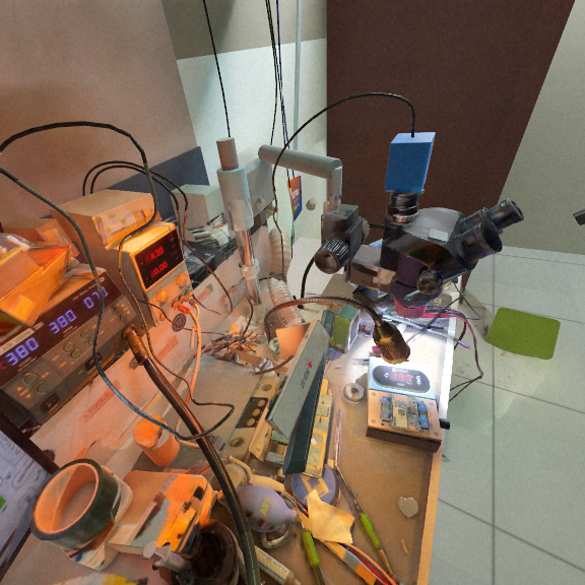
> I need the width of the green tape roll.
4.5in
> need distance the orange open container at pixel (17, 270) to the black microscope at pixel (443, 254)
21.7in
